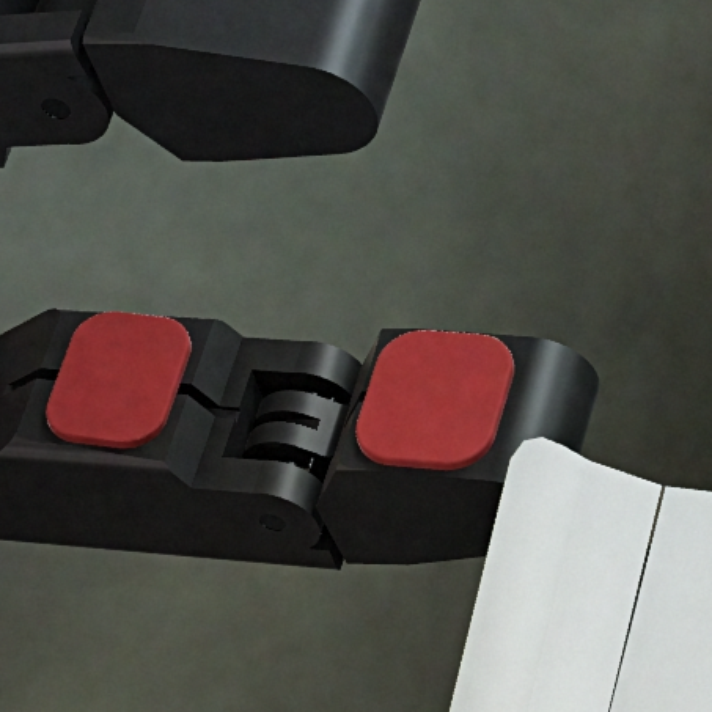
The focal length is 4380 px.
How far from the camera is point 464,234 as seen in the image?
74.52 inches

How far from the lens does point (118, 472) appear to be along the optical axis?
36.72 inches

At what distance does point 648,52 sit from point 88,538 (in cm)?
100.8

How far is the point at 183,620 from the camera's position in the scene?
1806mm

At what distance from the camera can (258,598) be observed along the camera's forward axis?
1.806 metres

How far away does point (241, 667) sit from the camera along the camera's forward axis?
5.868ft

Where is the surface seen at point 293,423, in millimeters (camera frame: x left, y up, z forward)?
(13, -14, 935)

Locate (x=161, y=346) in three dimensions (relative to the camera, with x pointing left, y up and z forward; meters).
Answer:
(0.042, 0.002, 0.944)

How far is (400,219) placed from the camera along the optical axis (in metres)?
1.903

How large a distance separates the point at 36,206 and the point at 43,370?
994 millimetres

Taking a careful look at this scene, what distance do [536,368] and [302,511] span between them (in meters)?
0.058

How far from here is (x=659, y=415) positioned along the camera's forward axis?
182.5 cm

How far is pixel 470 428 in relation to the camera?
2.979 feet

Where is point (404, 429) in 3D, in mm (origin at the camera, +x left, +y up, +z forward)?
(-10, -15, 912)

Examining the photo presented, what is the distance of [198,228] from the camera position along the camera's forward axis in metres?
1.917

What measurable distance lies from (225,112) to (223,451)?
128 mm
